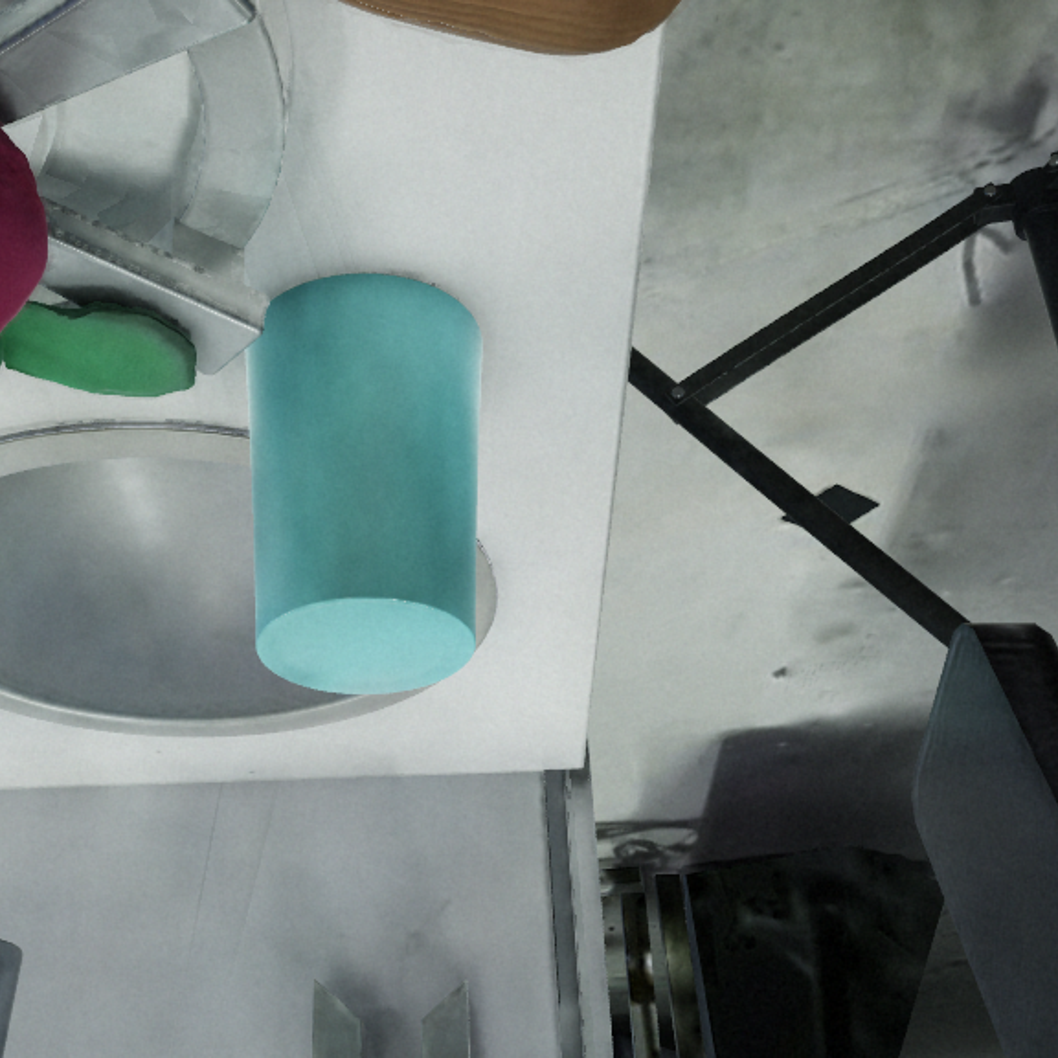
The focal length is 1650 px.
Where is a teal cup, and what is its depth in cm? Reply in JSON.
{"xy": [337, 522], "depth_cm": 28.4}
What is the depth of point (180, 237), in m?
0.277
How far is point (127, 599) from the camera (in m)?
0.487
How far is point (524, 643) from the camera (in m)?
0.444
